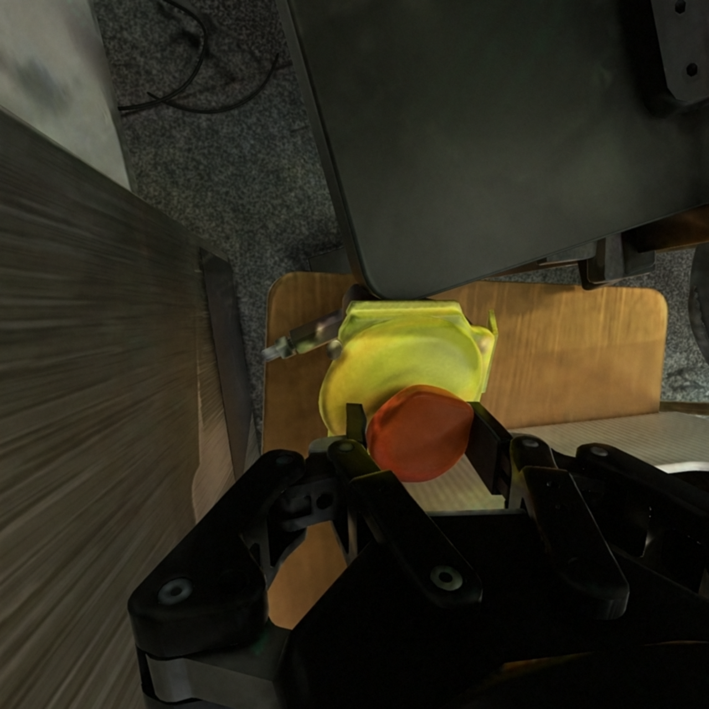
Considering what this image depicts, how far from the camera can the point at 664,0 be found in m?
0.163

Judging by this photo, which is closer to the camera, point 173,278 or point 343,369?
point 343,369

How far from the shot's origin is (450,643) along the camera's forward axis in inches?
2.47

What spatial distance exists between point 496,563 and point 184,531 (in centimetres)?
46.8

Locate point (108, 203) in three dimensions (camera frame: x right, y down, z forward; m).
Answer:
(-0.241, -0.149, 0.384)

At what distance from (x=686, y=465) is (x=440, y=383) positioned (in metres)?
0.155

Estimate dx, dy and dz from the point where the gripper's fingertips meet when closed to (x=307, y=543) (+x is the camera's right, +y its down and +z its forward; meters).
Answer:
(-0.060, 0.113, 0.125)

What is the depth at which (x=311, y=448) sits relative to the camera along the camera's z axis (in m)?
0.130

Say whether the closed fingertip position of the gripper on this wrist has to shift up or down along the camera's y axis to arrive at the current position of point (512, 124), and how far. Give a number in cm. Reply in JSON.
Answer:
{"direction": "up", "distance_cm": 13.2}

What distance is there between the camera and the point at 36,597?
231 millimetres

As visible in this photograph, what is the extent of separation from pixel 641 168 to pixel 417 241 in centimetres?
11.1

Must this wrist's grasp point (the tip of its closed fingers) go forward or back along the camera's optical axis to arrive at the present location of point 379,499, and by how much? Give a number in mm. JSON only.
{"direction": "back", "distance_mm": 81}

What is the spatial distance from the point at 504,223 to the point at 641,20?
10.0cm

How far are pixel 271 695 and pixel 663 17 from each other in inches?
10.34

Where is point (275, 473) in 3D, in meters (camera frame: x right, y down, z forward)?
(-0.022, 0.033, 0.107)

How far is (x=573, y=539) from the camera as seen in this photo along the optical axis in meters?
0.077

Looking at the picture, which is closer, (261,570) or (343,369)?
(261,570)

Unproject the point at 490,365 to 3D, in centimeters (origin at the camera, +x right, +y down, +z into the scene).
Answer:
(6.5, 0.5, 18.8)

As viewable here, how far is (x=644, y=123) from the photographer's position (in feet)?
0.592

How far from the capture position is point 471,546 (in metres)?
0.084

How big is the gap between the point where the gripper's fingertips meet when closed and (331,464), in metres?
0.063

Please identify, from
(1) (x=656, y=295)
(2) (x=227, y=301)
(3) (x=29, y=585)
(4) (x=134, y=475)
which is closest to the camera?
(3) (x=29, y=585)

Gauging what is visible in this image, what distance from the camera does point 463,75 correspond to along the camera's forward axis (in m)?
0.171

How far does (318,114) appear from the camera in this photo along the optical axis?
0.554 ft

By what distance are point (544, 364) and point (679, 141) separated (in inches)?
6.27

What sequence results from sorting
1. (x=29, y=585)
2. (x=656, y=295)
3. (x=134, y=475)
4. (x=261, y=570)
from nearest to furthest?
(x=261, y=570) < (x=29, y=585) < (x=656, y=295) < (x=134, y=475)

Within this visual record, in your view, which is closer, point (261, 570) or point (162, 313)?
point (261, 570)
